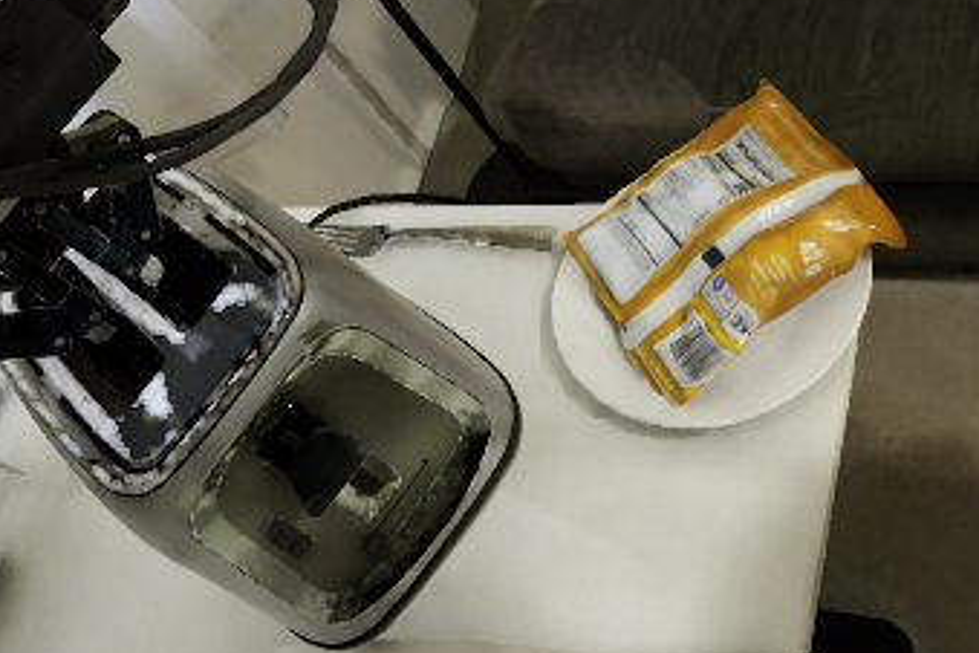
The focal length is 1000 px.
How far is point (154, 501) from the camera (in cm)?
40.7
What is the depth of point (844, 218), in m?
0.50
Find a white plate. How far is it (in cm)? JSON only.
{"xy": [786, 368], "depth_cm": 51.0}
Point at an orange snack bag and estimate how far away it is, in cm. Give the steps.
Location: (801, 223)
Endpoints: (618, 318), (843, 156)
Apparent size = sqrt((843 - 618)^2 + (318 - 156)^2) = 277 px
Real size ≈ 14.6 cm
Distance from the camera = focal length * real size / apparent size = 1000 * 14.6 / 277 = 52.7 cm
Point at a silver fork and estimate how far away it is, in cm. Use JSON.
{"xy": [512, 235], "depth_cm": 65.4}
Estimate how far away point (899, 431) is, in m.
1.18
